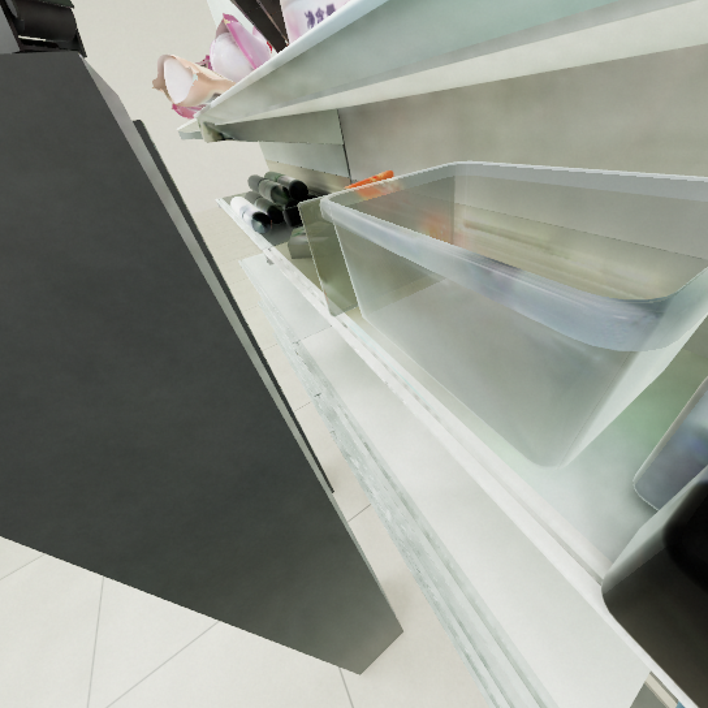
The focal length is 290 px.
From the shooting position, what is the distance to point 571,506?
0.654 ft

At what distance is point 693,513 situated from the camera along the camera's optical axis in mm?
101

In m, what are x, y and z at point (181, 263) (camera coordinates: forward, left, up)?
(0.148, 0.076, 0.044)

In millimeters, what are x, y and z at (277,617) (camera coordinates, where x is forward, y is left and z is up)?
(398, 78, -315)

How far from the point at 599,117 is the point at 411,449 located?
0.560 meters

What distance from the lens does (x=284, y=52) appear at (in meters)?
0.148

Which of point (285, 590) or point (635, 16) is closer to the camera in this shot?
point (635, 16)

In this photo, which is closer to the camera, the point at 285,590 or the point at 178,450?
the point at 178,450

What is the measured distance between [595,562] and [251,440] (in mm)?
243

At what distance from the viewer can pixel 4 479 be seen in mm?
170

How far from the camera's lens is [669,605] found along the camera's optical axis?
11.0 centimetres

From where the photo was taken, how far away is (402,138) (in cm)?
50.3

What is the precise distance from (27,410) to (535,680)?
53.7cm

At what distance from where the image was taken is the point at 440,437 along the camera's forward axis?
0.266 metres

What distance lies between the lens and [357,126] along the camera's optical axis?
0.613 meters

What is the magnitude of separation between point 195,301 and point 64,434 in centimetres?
8.9

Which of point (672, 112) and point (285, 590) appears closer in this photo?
point (672, 112)
